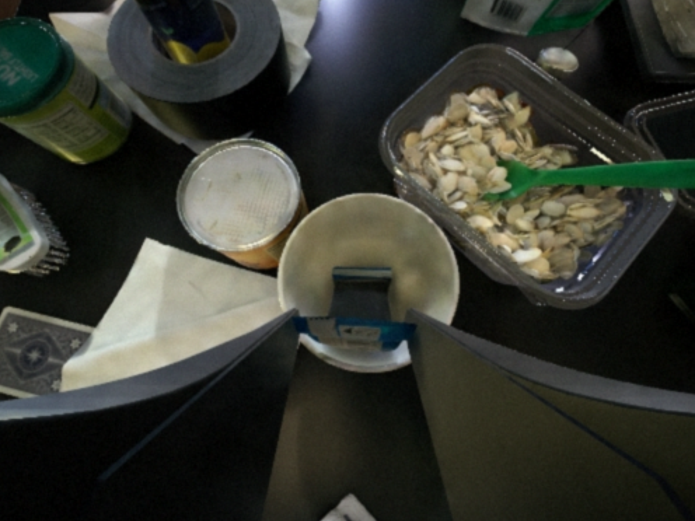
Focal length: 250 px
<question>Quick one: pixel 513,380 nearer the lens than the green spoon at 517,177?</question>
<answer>yes</answer>
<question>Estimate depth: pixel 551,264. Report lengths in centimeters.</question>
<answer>I'd estimate 19.2 cm.</answer>
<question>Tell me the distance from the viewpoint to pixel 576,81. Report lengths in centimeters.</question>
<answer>That's 27.9 cm.</answer>
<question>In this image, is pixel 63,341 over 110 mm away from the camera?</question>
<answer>yes</answer>
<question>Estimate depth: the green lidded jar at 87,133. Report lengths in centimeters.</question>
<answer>I'd say 22.6 cm.</answer>
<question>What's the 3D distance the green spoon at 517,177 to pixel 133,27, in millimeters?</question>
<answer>That's roughly 357 mm.</answer>
